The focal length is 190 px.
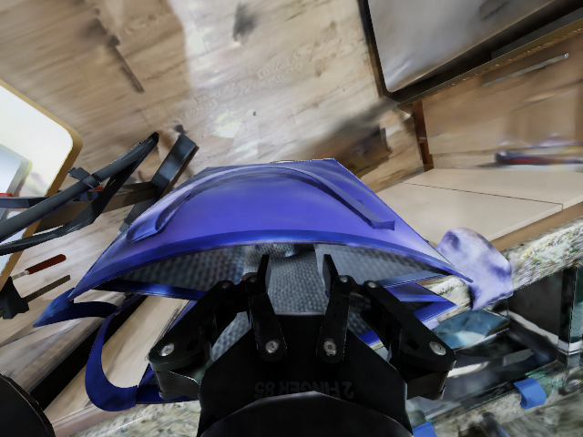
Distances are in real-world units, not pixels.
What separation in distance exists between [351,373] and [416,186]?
44.92 inches

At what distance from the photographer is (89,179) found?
0.109 m

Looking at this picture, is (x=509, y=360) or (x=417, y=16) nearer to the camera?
(x=509, y=360)

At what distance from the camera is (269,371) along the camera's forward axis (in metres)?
0.079

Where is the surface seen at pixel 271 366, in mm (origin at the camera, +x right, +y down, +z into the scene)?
(-8, 61, 77)

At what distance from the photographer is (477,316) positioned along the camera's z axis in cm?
59.0

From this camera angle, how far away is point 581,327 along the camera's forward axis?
48.9cm

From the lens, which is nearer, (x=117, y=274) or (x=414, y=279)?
(x=117, y=274)

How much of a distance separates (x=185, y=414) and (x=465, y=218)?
3.033 ft

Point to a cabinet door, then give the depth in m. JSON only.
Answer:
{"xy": [465, 112], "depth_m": 0.827}

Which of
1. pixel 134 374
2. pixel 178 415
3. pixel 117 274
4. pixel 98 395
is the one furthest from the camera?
pixel 134 374

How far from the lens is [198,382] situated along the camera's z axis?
0.260ft

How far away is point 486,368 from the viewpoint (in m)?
0.535

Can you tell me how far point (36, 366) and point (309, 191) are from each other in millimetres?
1085

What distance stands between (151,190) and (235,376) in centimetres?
112.1

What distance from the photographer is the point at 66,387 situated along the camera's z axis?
0.620m

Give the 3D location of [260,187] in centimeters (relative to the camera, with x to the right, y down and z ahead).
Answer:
(-4.1, -4.1, 24.2)

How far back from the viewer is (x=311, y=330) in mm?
97
